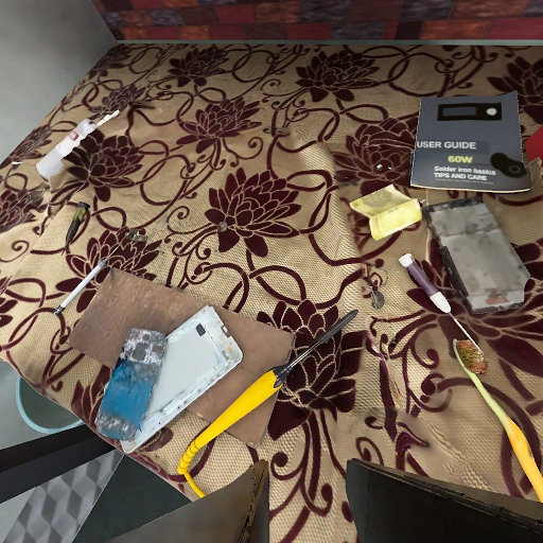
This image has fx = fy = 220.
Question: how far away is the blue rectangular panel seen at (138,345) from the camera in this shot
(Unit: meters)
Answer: 0.264 m.

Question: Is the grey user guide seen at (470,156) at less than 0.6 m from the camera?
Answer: Yep.

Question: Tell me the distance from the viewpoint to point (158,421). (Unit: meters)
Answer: 0.233 m.

